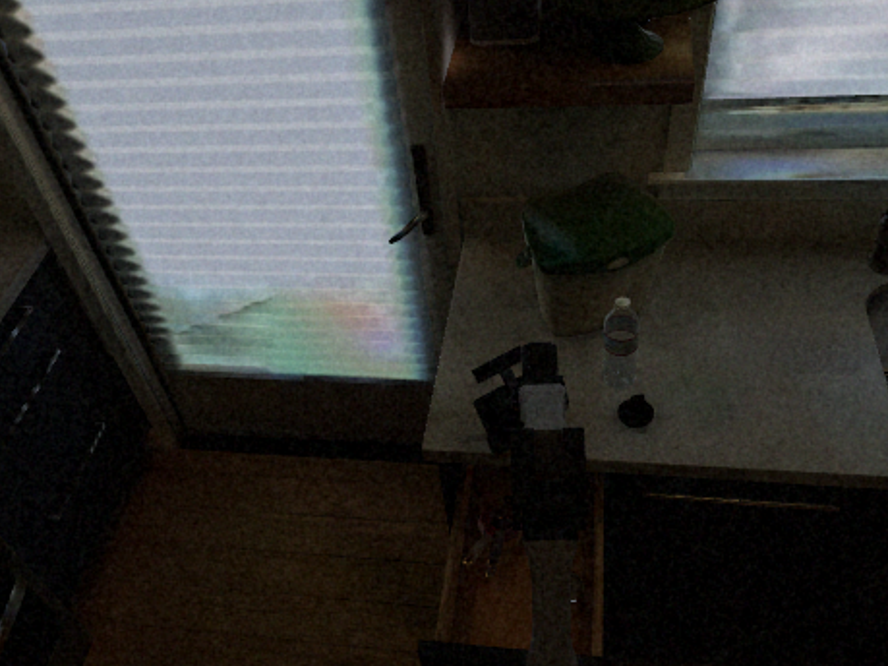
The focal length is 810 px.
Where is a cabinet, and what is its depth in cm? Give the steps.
Location: (697, 566)
Endpoints: (611, 557), (819, 579)
Apparent span = sqrt((819 - 611)^2 + (579 - 557)^2) = 209 px
Real span: about 41.2 cm
Depth = focal length * real span / apparent span = 810 * 41.2 / 209 = 159.7 cm
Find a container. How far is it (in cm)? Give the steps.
Location: (610, 241)
Endpoints: (534, 271), (675, 229)
Apparent span = sqrt((675 - 534)^2 + (271 - 229)^2) = 147 px
Real span: about 26.8 cm
Depth = focal length * real span / apparent span = 810 * 26.8 / 147 = 147.7 cm
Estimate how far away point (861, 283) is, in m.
1.658
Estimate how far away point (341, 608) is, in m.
2.321
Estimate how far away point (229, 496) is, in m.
2.634
